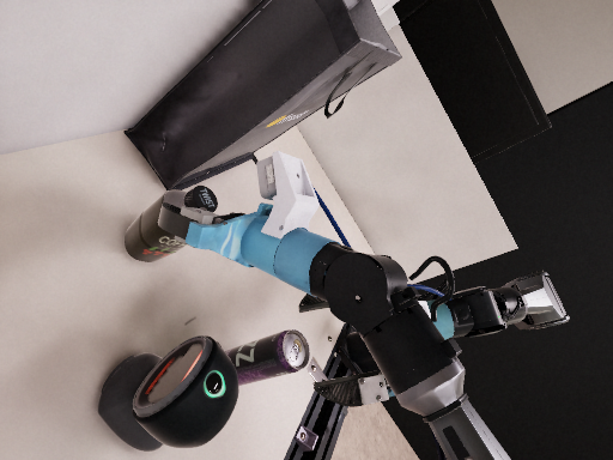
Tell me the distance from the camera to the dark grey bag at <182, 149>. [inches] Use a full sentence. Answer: The depth of the dark grey bag at <182, 149> is 23.3 inches.
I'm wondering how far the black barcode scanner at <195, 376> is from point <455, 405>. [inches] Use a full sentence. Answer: The distance from point <455, 405> to the black barcode scanner at <195, 376> is 9.8 inches.
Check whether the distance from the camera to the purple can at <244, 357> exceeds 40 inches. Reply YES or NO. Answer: NO
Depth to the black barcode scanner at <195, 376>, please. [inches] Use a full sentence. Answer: The black barcode scanner at <195, 376> is at a depth of 14.3 inches.
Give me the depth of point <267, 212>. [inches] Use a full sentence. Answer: Point <267, 212> is at a depth of 15.5 inches.
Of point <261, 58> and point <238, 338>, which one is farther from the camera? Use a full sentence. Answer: Depth comparison of point <238, 338> and point <261, 58>: the farther is point <238, 338>.
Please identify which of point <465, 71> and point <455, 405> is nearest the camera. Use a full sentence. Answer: Between point <465, 71> and point <455, 405>, the one more in the foreground is point <455, 405>.
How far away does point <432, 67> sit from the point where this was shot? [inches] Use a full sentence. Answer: As far as I can tell, point <432, 67> is 46.8 inches from the camera.
